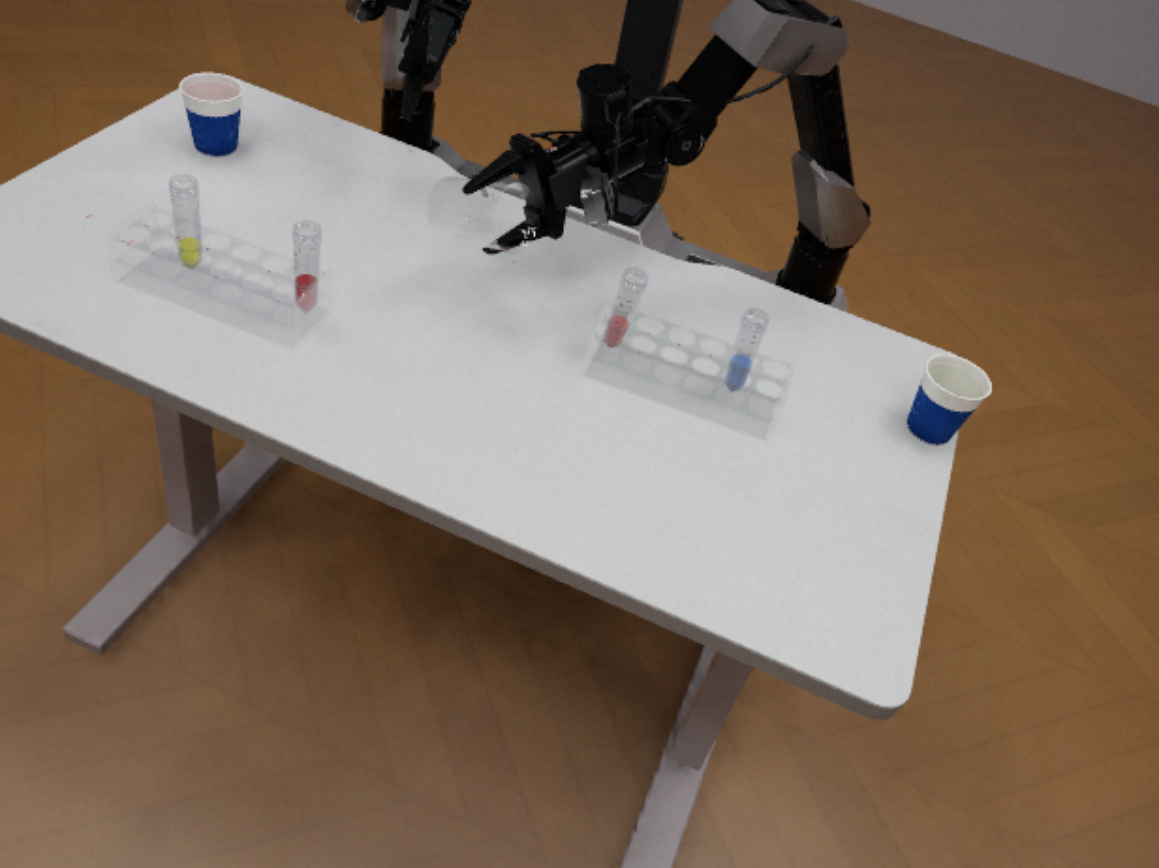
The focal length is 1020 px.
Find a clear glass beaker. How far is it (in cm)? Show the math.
Location: (500, 205)
Edge pixels: (426, 211), (538, 221)
Size in pixels = √((538 − 426)² + (221 − 211)²) = 112 px
True size ≈ 12.3 cm
Depth = focal length × true size ÷ size in pixels = 1020 × 12.3 ÷ 112 = 112.0 cm
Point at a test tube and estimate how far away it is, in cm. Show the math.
Location: (748, 320)
Edge pixels: (738, 364), (759, 308)
Size in pixels = √((759 − 738)² + (364 − 308)²) = 60 px
True size ≈ 6.6 cm
Depth = focal length × true size ÷ size in pixels = 1020 × 6.6 ÷ 60 = 112.2 cm
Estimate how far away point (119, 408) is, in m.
1.913
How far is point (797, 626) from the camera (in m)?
0.973
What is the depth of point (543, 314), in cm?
124.4
